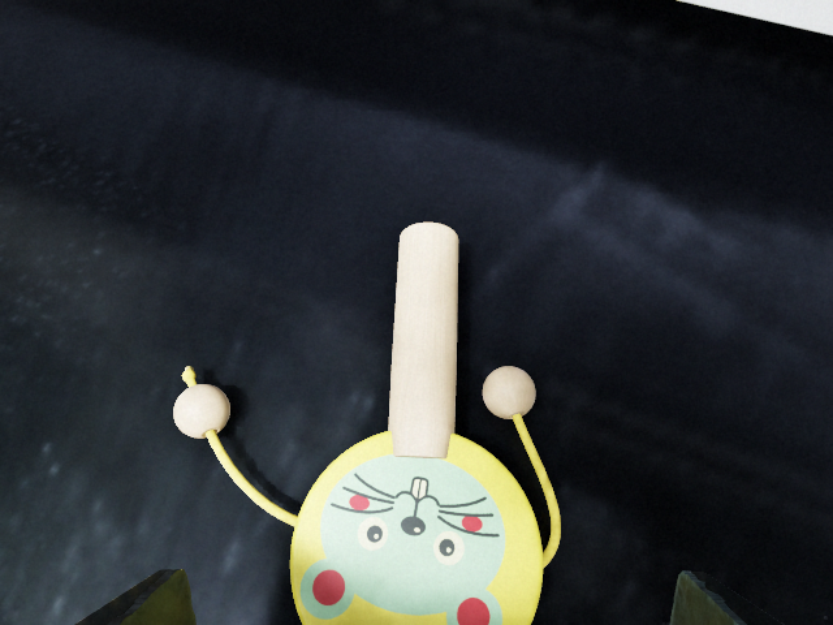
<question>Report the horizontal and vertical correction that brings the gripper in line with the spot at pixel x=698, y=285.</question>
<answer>0.070 m right; 0.030 m up</answer>
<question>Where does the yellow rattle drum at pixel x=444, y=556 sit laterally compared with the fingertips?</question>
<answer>0.003 m right</answer>
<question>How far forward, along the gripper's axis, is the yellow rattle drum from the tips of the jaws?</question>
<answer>Roughly 0.021 m</answer>
